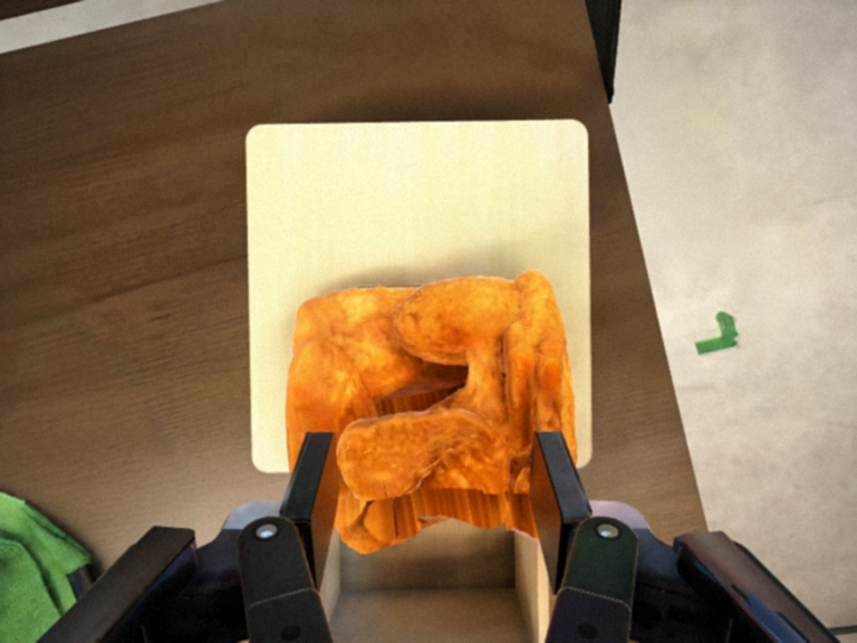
the spot at (512, 477) lateral offset from jaws: 2.8 centimeters right.
the spot at (416, 143) from gripper fingertips: 15.0 centimeters.
fingertip distance (the spot at (117, 360)): 28.4 centimeters.
